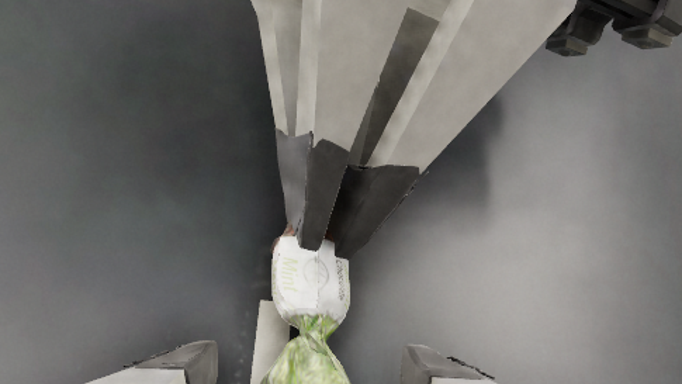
What's the straight-line gap from fingertip to the surface at column 207, row 99? Answer in centimeters.

The Euclidean distance from the gripper fingertips to the surface at column 207, row 99 is 9 cm.

Sideways and up-down adjustment to point the claw at the surface at column 298, row 165? Answer in centimeters.

Getting the TCP in line with the surface at column 298, row 165 takes 0 cm to the left and 4 cm up.

How far in front of the end effector tip, along its axis, is the surface at column 298, row 165? Answer in centimeters.

The forward offset of the surface at column 298, row 165 from the gripper's fingertips along the gripper's pointing direction is 2 cm.

